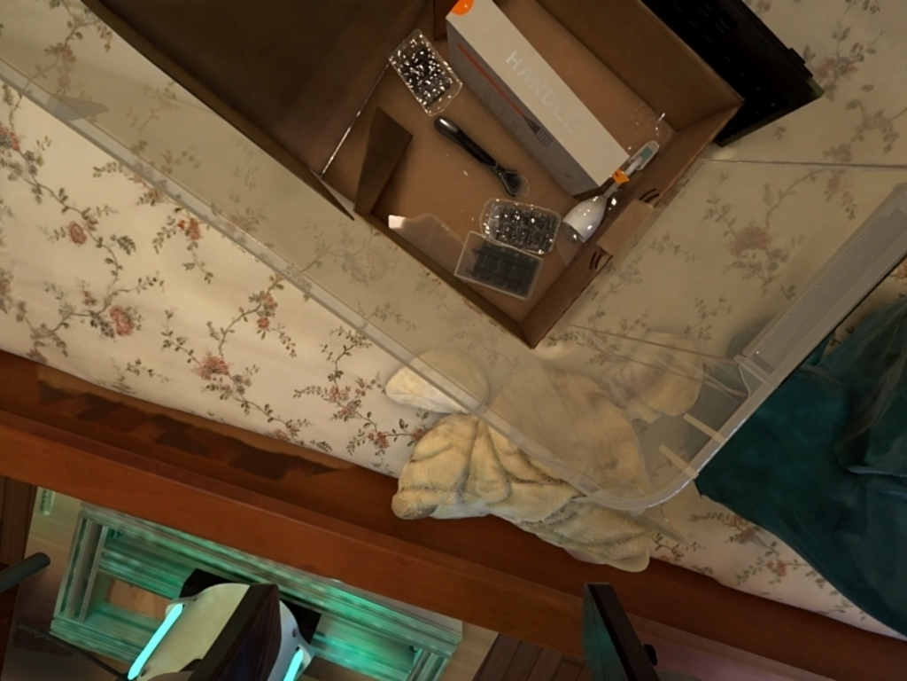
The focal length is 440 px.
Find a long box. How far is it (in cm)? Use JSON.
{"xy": [526, 75], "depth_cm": 35.8}
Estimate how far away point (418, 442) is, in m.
0.56
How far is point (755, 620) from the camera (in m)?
0.59
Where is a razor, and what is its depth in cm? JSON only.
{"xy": [519, 187], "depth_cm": 48.0}
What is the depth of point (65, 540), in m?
0.59
